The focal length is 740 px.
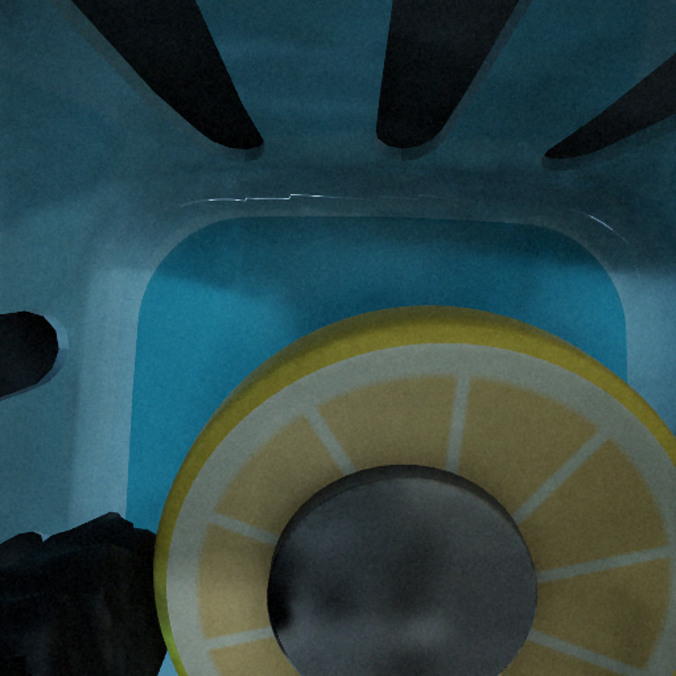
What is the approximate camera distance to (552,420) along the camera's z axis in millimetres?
63

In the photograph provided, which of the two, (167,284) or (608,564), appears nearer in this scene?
(608,564)

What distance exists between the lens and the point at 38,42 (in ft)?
0.238

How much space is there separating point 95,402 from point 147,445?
0.011 metres

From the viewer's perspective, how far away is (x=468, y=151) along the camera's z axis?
0.111m

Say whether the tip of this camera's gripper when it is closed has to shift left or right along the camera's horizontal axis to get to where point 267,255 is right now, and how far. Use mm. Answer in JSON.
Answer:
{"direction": "left", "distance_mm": 21}

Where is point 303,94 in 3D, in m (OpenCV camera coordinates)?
(-0.004, -0.029, 0.090)

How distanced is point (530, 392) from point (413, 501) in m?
0.013

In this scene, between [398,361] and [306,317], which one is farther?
[306,317]

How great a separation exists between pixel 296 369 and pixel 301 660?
0.087ft

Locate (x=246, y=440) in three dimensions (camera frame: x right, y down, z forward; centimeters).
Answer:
(-0.8, 0.9, 6.4)

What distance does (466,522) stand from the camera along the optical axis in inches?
2.46

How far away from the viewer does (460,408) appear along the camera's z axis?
0.063m

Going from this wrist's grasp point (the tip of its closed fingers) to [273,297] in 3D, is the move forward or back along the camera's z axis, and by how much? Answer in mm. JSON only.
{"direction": "forward", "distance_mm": 45}

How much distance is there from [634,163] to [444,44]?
0.126ft

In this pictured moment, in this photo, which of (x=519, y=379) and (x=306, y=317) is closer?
(x=519, y=379)

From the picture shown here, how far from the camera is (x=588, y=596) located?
2.67 inches

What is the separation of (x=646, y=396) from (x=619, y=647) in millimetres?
67

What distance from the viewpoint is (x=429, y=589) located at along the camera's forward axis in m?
0.064

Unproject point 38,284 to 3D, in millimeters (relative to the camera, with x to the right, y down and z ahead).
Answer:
(-44, -8, 110)

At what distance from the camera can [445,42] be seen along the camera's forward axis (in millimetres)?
125

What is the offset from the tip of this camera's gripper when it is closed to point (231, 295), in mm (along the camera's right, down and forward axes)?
(-27, -30, 45)

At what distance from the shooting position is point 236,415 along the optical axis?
63mm

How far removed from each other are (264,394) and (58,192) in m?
0.058

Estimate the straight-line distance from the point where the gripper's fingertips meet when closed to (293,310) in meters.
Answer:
0.055
